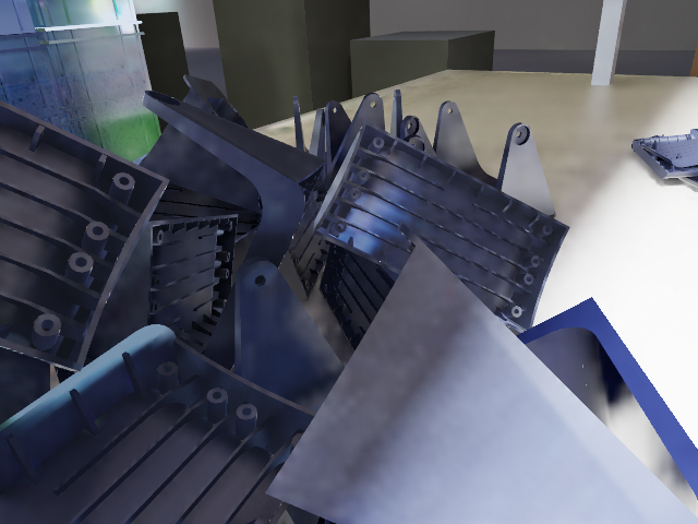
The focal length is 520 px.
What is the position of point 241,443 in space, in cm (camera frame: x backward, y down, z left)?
(-15.7, 5.5, 3.2)

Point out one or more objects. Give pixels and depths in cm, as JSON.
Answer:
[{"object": "bracket", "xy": [281, 216], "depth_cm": 24.5}]

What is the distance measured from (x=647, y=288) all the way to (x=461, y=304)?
336 millimetres

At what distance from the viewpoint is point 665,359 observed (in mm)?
315

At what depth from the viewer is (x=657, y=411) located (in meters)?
0.189

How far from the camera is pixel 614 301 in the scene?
14.77 inches

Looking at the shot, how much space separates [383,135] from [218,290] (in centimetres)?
15.7

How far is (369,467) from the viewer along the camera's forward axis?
11.7cm

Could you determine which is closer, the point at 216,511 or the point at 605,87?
the point at 216,511

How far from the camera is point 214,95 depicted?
416 mm

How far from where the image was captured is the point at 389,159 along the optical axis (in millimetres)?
296

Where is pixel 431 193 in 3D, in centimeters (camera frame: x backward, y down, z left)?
(-30.1, -3.9, -4.8)

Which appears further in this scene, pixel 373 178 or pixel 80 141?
pixel 373 178

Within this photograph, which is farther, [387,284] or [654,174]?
[654,174]

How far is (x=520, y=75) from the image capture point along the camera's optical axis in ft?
4.408

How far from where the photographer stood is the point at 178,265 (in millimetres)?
273

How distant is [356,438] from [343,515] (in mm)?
17

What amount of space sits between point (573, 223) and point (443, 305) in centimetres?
43.2
